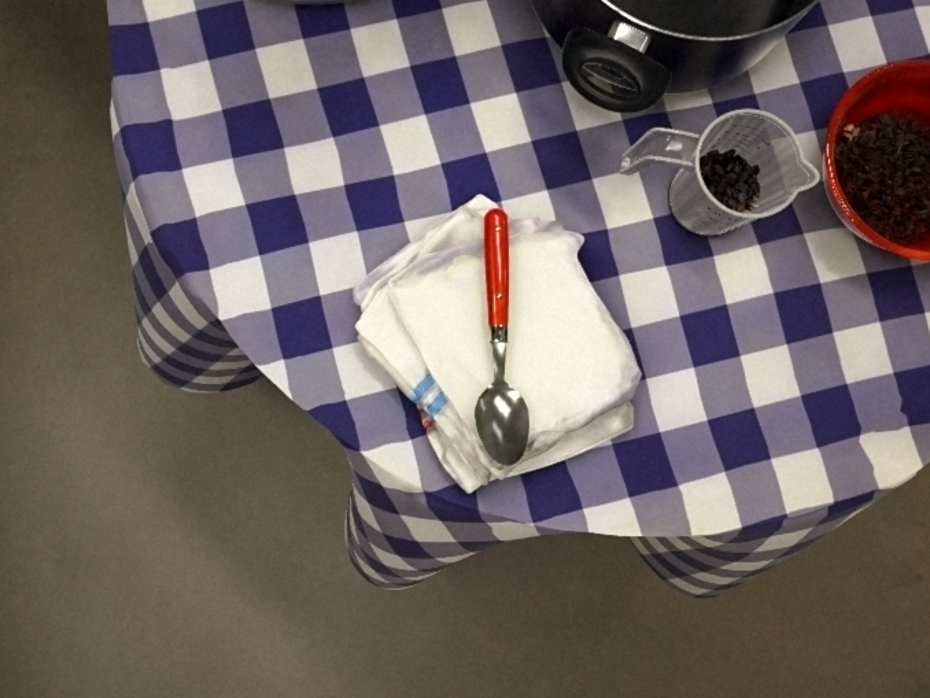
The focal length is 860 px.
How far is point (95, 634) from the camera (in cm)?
136.7
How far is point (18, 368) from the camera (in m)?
1.406
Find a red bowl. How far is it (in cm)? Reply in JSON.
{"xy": [903, 91], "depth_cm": 71.5}
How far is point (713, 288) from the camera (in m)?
0.720
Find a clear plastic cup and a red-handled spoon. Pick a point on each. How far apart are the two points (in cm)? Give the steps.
Clear plastic cup: pixel (756, 143), depth ≈ 68.2 cm
Red-handled spoon: pixel (495, 429), depth ≈ 64.1 cm
Offset across the image ≈ 30.8 cm
Depth offset = 68.2 − 64.1 = 4.1 cm
Distance = √(offset across the image² + depth offset²) = √(30.8² + 4.1²) = 31.1 cm
